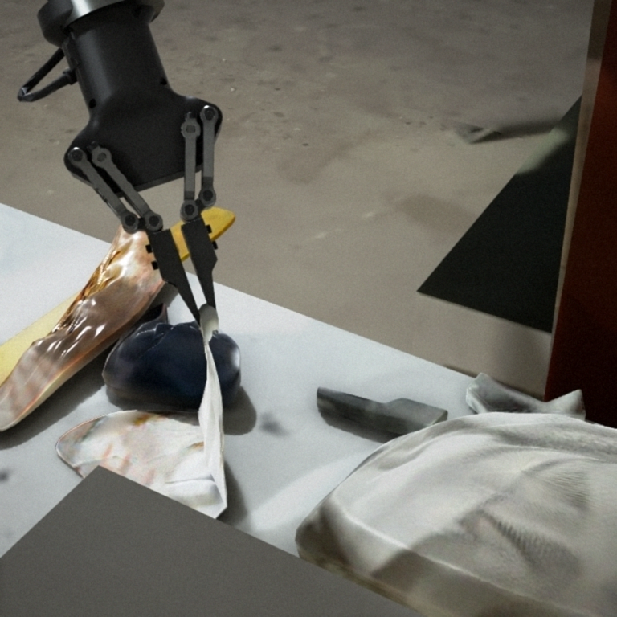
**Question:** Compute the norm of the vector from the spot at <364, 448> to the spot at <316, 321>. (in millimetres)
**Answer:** around 137 mm

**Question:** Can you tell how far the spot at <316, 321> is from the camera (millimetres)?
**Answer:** around 797 mm

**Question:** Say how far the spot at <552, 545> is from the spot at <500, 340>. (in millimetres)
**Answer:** around 1467 mm

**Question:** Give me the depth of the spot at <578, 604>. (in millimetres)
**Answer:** around 532 mm

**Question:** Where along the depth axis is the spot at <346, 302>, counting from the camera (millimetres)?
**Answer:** around 2328 mm

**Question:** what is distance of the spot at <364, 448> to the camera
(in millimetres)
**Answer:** around 690 mm

